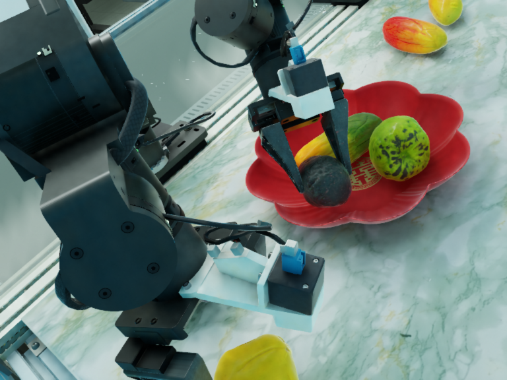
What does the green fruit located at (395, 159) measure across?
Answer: around 2.5 inches
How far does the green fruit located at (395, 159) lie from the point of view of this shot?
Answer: around 21.3 inches
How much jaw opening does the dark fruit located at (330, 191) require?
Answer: around 1.8 inches
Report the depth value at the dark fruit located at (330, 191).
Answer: around 19.6 inches
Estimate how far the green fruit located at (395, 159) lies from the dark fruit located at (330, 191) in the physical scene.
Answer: around 3.7 inches
